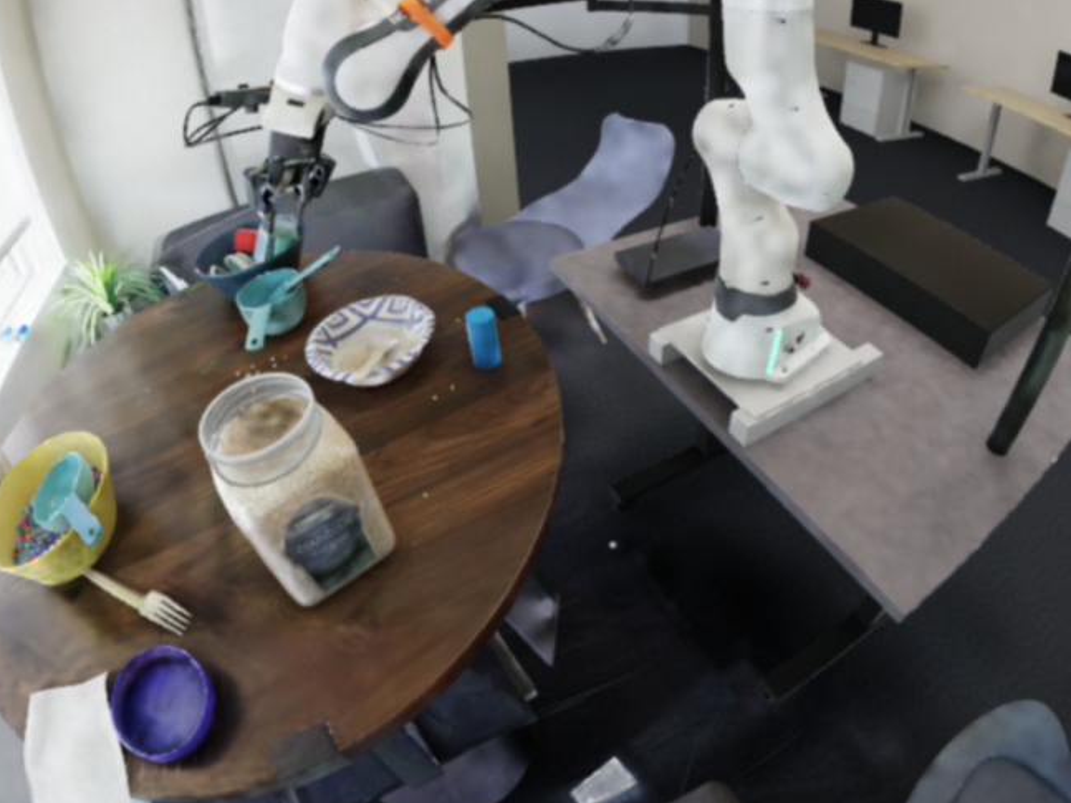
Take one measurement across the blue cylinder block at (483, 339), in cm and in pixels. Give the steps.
Actual size ~ 6.5 cm
Endpoints: (478, 308), (488, 369)
Size in the image = sqrt((488 - 478)**2 + (369 - 308)**2) = 62 px
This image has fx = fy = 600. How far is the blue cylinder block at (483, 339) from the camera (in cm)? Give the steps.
Distance = focal length * actual size / size in the image = 600 * 6.5 / 62 = 62.9 cm
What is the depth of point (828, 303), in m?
1.142
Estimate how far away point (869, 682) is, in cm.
125.4
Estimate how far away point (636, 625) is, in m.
1.449
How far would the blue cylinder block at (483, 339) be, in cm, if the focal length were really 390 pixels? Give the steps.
Distance = focal length * actual size / size in the image = 390 * 6.5 / 62 = 40.9 cm
